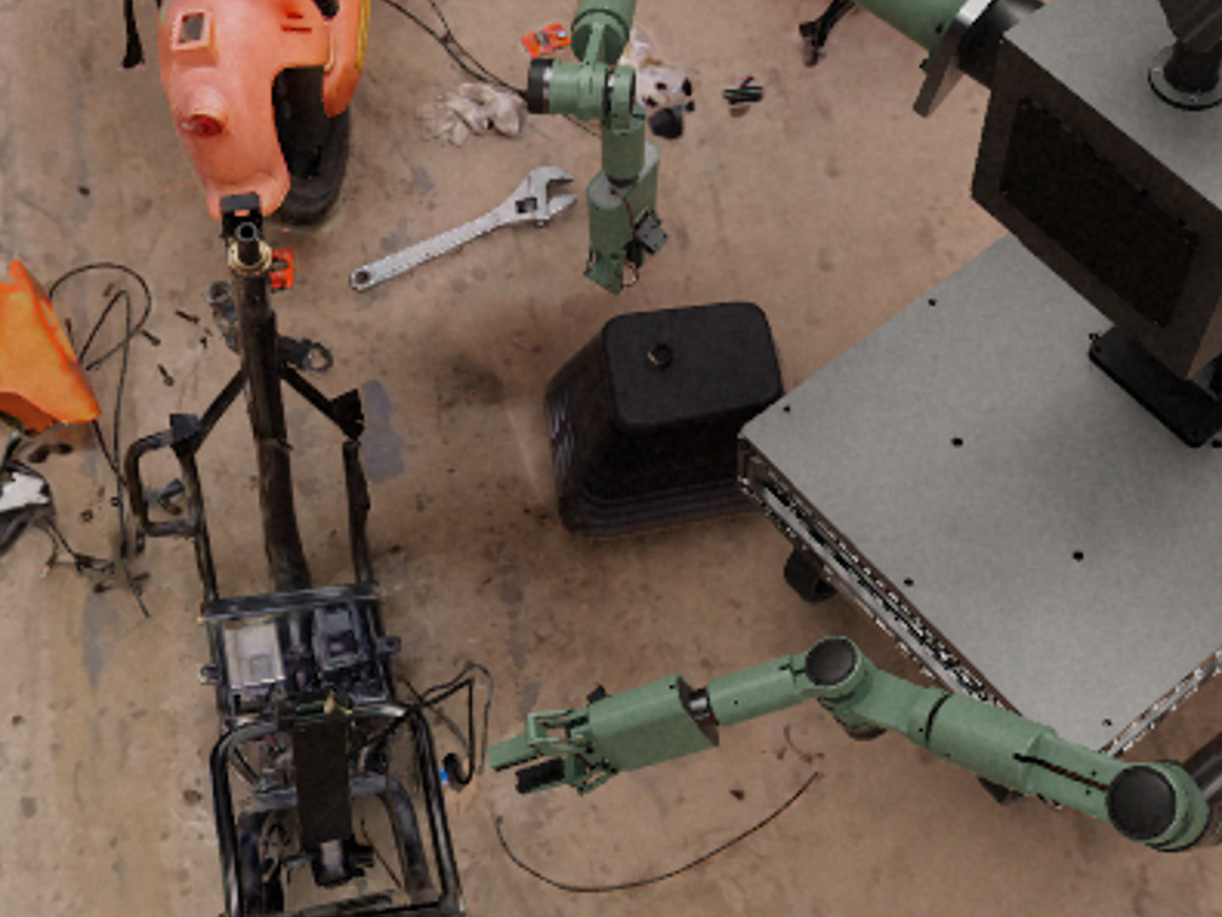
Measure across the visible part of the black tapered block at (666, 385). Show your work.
Actual size ~ 28.9 cm
Edges: (655, 309), (686, 524)
Size in the image = sqrt((686 - 655)**2 + (524 - 309)**2) = 217 px
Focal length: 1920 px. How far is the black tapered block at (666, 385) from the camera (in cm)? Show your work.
Distance = focal length * actual size / size in the image = 1920 * 28.9 / 217 = 255.7 cm
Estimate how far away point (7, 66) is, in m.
3.006
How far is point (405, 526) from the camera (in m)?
2.563
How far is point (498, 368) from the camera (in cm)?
268.1
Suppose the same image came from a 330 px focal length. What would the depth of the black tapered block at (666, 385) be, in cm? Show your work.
Distance = focal length * actual size / size in the image = 330 * 28.9 / 217 = 43.9 cm
